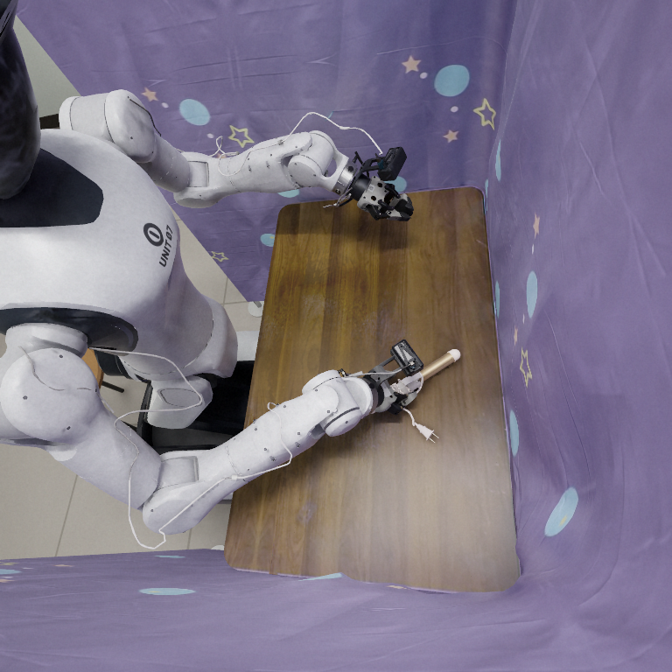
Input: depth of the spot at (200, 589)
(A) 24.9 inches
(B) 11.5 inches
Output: A
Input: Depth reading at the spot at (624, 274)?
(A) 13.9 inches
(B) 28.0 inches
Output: A
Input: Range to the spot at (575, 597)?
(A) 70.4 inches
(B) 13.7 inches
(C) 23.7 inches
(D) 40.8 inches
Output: B
